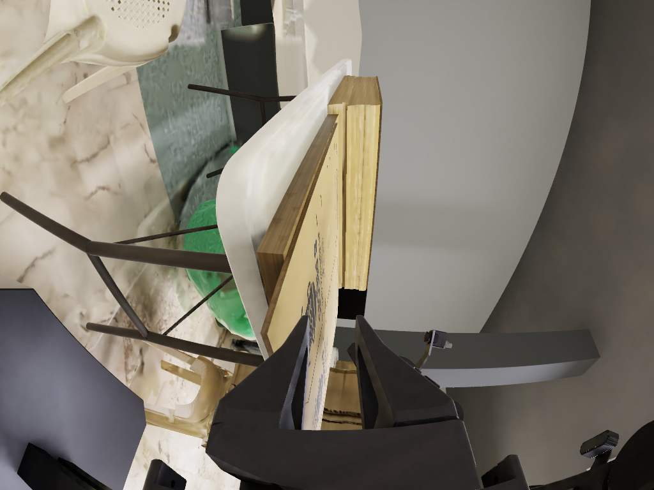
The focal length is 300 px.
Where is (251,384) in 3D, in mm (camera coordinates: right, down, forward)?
(-23, 43, 82)

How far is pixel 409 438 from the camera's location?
63 millimetres

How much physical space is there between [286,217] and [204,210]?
1.224m

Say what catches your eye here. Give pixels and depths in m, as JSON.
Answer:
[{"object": "cream plastic stool", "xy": [128, 47], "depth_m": 0.327}]

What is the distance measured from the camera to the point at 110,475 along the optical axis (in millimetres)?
452

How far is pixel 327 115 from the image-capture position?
50.8 cm

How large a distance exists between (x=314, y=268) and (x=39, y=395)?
1.985 ft

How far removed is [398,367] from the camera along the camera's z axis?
0.302ft

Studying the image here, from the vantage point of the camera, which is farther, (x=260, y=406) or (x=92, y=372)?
(x=92, y=372)

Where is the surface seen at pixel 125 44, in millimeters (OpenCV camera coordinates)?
(-323, -322, 317)

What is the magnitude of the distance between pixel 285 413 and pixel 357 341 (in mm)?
62

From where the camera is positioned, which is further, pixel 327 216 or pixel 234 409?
pixel 327 216

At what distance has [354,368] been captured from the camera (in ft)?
4.949

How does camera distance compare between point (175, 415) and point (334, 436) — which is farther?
point (175, 415)

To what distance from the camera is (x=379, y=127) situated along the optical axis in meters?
0.530

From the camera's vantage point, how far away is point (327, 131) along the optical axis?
1.418ft

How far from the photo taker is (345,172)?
0.601m

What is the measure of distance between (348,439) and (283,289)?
0.142 metres
